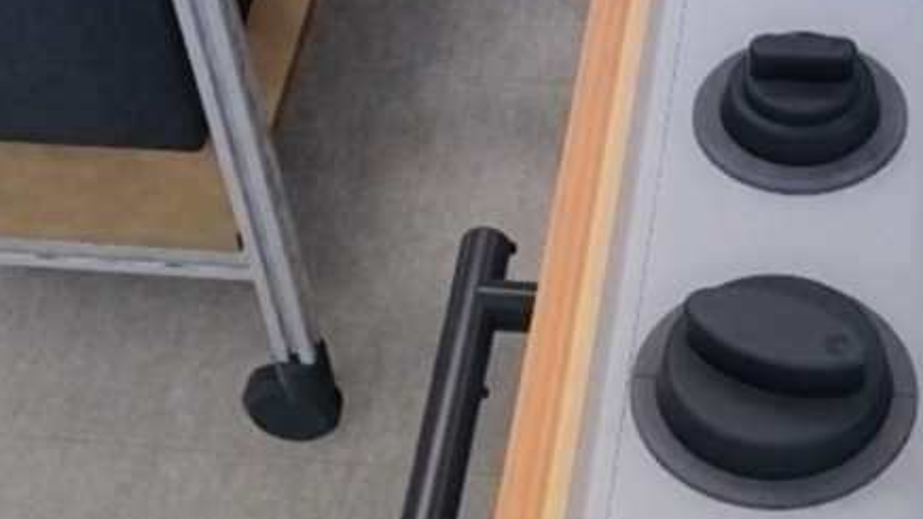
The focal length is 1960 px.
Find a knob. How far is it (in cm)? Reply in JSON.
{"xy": [786, 111], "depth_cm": 43.0}
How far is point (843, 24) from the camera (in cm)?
46.5
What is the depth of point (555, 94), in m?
1.23
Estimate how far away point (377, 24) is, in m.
1.28
